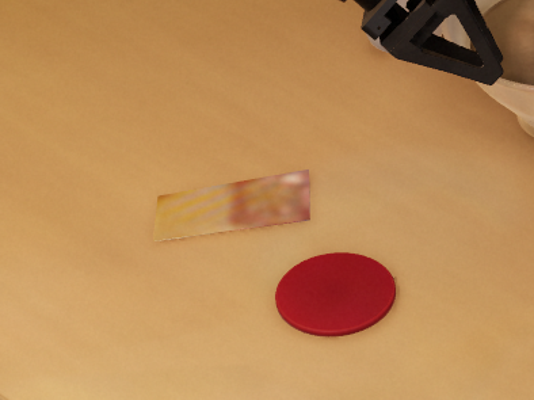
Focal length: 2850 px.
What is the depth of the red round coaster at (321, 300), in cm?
213.8
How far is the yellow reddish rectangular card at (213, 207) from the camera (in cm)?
217.8
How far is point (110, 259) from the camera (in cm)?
216.8
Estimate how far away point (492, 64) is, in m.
2.051
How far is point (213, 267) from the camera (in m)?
2.153
